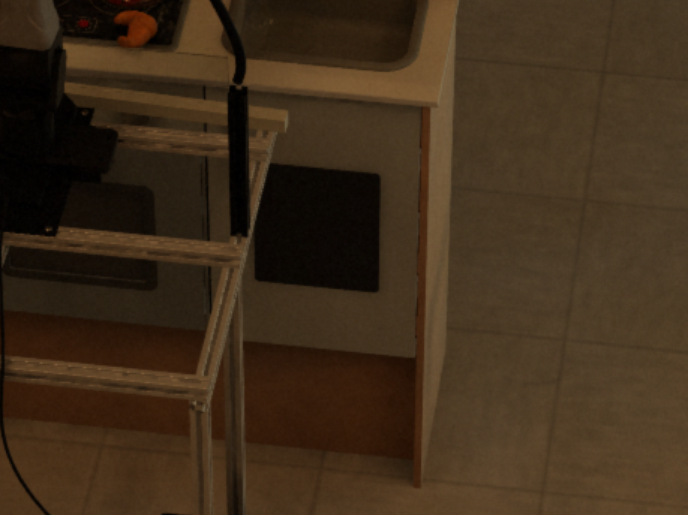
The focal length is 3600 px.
what depth is the bread located at (143, 30) at
Give it in feet.
14.5 feet
Camera-to-point (595, 30) range? Give it in feet.
18.2 feet
I'd like to know which is nearer the camera: point (2, 159) or point (48, 430).
Point (2, 159)
Looking at this photo, what's the depth of point (281, 451)? Give it in feet.
16.0 feet
What's the distance to point (600, 451) from the camera position? Give it in feet.
16.0 feet
Give the depth of point (323, 231) relative to the camera. Give it in feet.
14.8 feet
